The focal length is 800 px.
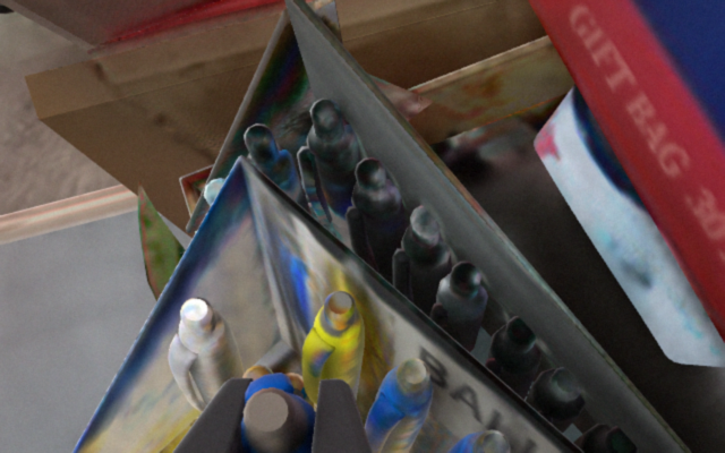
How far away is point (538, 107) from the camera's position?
0.988 feet

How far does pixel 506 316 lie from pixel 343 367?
3.7cm

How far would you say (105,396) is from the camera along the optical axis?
0.162 m

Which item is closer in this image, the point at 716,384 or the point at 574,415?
the point at 574,415

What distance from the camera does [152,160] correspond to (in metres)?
0.485

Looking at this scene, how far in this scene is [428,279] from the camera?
0.564 feet

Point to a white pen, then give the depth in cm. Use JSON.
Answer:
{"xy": [210, 355], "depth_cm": 13.6}

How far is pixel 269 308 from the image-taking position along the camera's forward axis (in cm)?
20.1

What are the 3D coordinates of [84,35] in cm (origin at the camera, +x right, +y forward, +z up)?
(-14.2, 41.0, 9.8)

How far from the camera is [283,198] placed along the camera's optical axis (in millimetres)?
134

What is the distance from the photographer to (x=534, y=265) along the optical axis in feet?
0.937

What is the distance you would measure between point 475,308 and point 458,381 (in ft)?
0.101

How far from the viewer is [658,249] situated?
210mm

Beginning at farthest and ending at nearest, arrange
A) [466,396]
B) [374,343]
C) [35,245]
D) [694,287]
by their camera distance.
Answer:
[35,245] → [694,287] → [374,343] → [466,396]

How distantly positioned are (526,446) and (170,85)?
32.7cm

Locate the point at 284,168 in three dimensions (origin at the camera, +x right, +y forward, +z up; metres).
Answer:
(-0.017, 0.173, 0.013)

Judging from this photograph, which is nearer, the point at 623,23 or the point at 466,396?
the point at 466,396

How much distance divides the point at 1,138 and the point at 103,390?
29.8 centimetres
